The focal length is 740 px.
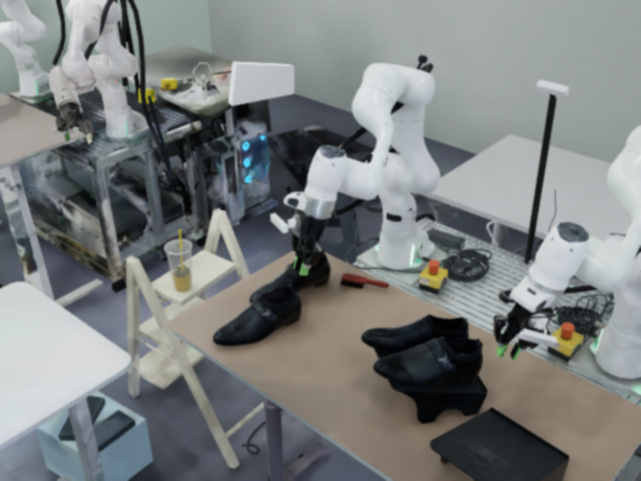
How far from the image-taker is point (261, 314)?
2060 millimetres

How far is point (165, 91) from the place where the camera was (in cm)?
370.3

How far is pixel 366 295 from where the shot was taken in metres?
2.26

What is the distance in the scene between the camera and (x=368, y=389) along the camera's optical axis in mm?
1908

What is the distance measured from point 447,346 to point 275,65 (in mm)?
1786

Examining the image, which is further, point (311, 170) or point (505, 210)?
point (505, 210)

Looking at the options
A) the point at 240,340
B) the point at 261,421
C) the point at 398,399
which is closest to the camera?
the point at 398,399

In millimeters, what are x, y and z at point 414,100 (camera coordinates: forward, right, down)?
(2168, 274, -409)

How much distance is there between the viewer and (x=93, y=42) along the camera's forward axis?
3.02m

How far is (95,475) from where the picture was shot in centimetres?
246.5

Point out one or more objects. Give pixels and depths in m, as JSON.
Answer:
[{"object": "black shoe stand", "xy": [472, 448], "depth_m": 1.599}, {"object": "emergency stop button", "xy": [565, 340], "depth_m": 2.188}, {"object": "drink", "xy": [182, 276], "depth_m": 2.594}, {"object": "step ladder", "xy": [163, 373], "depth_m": 3.057}]

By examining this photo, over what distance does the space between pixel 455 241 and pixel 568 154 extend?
0.81 m

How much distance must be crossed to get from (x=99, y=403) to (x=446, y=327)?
1.47 metres

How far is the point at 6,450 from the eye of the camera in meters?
2.89

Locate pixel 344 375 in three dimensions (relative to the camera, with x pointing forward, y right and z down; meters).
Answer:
(1.954, 0.062, 0.355)

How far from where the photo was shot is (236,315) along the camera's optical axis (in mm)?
2176

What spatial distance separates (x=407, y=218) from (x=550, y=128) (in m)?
0.55

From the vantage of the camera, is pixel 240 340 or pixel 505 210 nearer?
pixel 240 340
